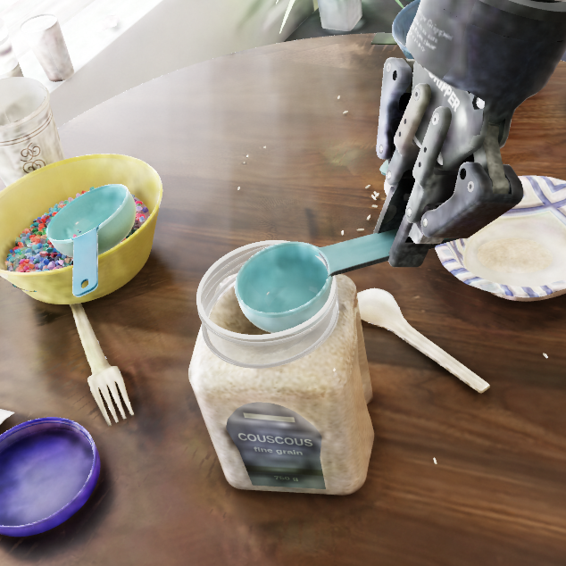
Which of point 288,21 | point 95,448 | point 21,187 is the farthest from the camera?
point 288,21

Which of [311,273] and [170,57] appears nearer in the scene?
[311,273]

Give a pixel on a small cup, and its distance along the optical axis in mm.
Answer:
(51,48), 1452 mm

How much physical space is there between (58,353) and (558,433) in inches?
16.04

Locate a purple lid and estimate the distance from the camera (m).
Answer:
(43, 465), 0.627 m

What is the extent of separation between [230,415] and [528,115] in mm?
505

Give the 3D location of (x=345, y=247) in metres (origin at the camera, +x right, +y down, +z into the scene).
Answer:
(0.038, -0.021, 0.509)

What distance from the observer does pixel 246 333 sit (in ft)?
1.77

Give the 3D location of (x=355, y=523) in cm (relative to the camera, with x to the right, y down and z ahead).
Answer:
(4.8, 15.8, 55.2)

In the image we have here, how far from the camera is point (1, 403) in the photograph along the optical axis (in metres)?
0.68

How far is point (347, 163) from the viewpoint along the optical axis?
84.4 cm

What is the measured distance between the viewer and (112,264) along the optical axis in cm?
71.1

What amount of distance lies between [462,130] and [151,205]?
0.42 m

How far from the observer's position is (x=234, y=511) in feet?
1.88

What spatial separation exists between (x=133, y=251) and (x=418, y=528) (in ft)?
1.11

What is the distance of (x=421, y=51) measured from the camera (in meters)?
0.41

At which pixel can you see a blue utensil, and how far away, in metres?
[104, 214], 0.780 metres

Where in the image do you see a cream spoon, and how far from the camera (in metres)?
[380,306], 0.689 metres

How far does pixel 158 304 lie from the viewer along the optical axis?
0.74 meters

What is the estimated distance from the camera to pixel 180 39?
5.820 ft

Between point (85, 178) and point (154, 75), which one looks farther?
point (154, 75)
